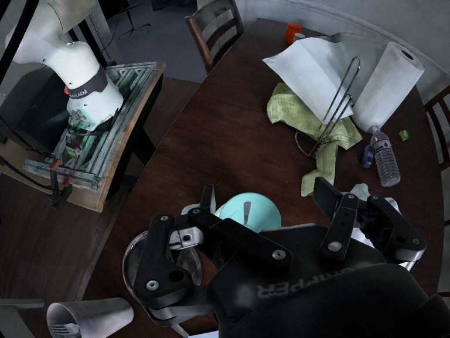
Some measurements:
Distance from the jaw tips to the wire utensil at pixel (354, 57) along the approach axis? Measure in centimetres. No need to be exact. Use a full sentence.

The approach depth from the fingertips to the wire utensil is about 17 centimeters.

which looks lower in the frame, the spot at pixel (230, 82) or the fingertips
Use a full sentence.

The fingertips are lower in the frame.

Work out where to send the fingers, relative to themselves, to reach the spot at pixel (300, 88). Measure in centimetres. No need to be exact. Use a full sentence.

I can touch the spot at pixel (300, 88) with my fingertips by moving 18 centimeters right, 11 centimeters up and 38 centimeters forward.

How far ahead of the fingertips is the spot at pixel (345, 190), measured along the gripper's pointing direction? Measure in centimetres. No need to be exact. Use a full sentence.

Only counting the approach direction, the spot at pixel (345, 190) is forward of the fingertip plane by 24 centimeters.

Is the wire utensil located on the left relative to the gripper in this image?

No.

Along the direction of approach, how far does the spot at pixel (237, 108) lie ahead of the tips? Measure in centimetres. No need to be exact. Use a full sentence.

Looking down the gripper's axis, the fingertips are behind the spot at pixel (237, 108) by 44 centimeters.

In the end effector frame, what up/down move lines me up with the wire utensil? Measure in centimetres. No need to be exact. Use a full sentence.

On the wrist cam picture, the wire utensil is away from where the fingers aim, vertically, by 17 centimeters up.

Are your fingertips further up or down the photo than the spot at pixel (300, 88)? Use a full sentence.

In the photo, the fingertips appear further down.

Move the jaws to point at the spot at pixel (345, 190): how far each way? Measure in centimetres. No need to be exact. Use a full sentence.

The planar move that aligns the end effector with the spot at pixel (345, 190) is 28 centimeters right and 14 centimeters down.

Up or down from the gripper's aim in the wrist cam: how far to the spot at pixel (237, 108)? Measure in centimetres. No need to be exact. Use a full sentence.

Viewed through the wrist-mounted camera, the spot at pixel (237, 108) is displaced vertically from the gripper's boresight by 4 centimeters up.

